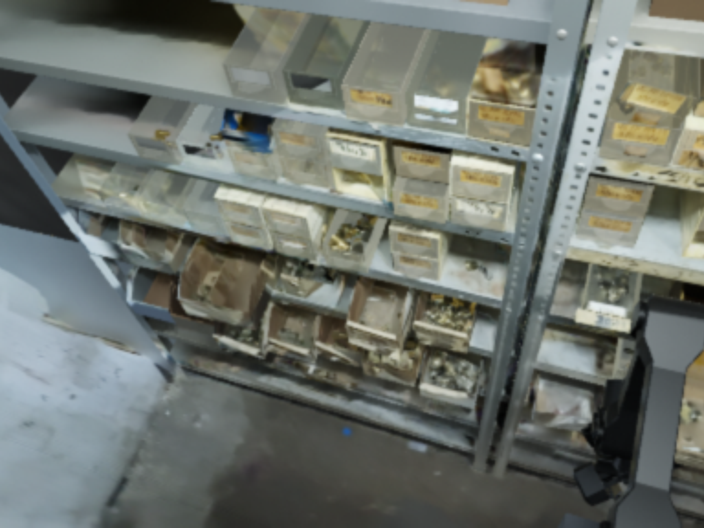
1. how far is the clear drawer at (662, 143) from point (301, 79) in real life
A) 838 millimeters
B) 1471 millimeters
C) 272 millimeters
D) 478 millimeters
D) 478 millimeters
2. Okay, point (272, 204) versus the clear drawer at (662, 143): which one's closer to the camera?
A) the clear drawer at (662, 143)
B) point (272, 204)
A) the clear drawer at (662, 143)
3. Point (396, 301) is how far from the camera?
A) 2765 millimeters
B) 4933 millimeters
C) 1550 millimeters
C) 1550 millimeters
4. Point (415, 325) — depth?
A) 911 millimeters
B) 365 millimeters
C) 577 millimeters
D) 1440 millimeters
D) 1440 millimeters
